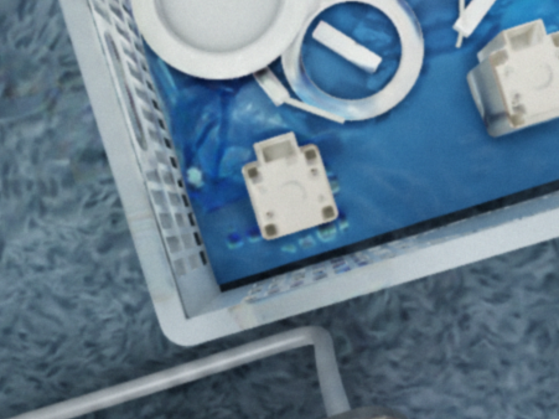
Prompt: depth of the white plastic socket box at (517, 97)
(Unit: cm)
Response: From the lens, the white plastic socket box at (517, 97) is about 39.4 centimetres away.

Prompt: Is distance camera to pixel (400, 344) smaller than 90 centimetres? Yes or no?
Response: Yes

Prompt: Report the depth value at pixel (475, 88). (Unit: cm)
Response: From the viewpoint of this photo, pixel (475, 88) is 44.0 centimetres away.

Prompt: Could you estimate how far the small white ring at (404, 27) is from the camera? (Unit: cm)
Response: Relative to the camera, the small white ring at (404, 27) sits at a depth of 44.4 centimetres.

Prompt: Report the depth value at pixel (226, 212). (Unit: cm)
Response: In camera coordinates, pixel (226, 212) has a depth of 44.5 centimetres.

Prompt: Taking depth into account, what's the distance between the small white ring at (404, 27) and the white plastic socket box at (517, 97)? (Unit: cm)
Response: Between the small white ring at (404, 27) and the white plastic socket box at (517, 97), the distance is 11.2 centimetres.

